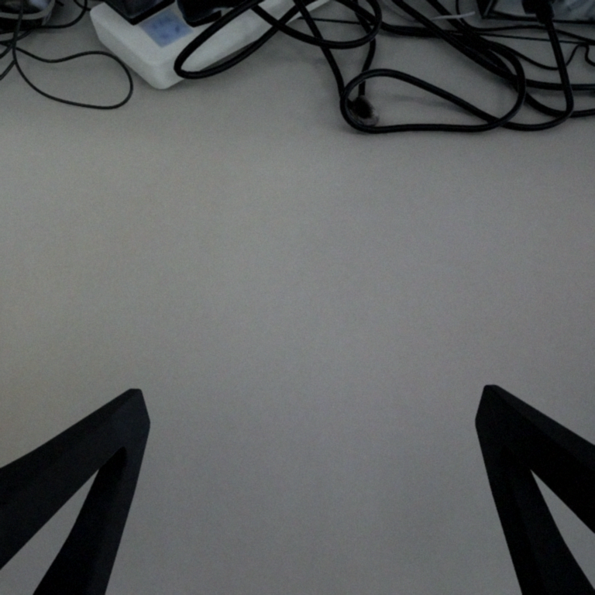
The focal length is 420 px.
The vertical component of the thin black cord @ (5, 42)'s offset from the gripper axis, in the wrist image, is 85 mm up.
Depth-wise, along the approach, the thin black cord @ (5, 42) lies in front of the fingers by 337 mm.
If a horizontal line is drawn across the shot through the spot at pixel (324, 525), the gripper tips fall above it.
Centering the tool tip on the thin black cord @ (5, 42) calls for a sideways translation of 265 mm left.
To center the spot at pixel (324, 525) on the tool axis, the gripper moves 12 mm right and 171 mm down.
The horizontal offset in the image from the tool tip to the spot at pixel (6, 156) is 238 mm left.
